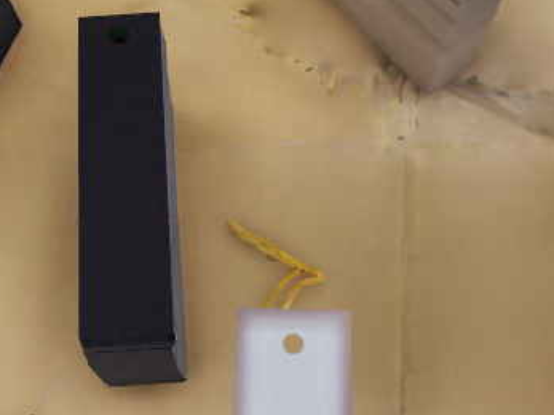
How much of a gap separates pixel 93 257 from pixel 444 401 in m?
0.152

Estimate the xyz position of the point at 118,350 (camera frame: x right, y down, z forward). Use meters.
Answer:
(-0.055, 0.050, 0.320)

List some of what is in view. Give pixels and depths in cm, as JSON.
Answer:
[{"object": "twisted rubber band", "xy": [281, 284], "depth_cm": 38.2}]

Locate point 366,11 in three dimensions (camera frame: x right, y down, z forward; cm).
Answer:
(4.1, -8.9, 42.4)

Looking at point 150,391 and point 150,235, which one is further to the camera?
point 150,391

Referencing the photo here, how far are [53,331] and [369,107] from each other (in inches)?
6.73

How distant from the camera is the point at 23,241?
39.2 cm

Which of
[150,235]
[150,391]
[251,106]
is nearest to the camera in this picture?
[150,235]

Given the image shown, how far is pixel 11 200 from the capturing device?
40.0 centimetres

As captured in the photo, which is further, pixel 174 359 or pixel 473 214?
pixel 473 214

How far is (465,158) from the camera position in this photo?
412 millimetres

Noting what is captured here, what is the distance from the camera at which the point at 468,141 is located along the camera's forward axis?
416 mm

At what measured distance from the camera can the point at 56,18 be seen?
43.9 cm

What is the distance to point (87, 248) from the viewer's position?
31.3 centimetres

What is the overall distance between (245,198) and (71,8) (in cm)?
13.1

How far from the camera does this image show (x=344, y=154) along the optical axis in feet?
1.352

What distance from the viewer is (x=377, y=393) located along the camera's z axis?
1.207 ft

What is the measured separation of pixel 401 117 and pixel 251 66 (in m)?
0.073
